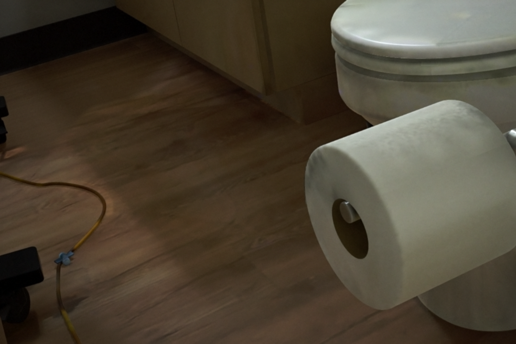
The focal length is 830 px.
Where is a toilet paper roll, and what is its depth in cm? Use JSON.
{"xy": [456, 207], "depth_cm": 52.4}
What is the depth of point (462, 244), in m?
0.533
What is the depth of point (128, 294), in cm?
137.9
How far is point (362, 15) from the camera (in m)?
1.046
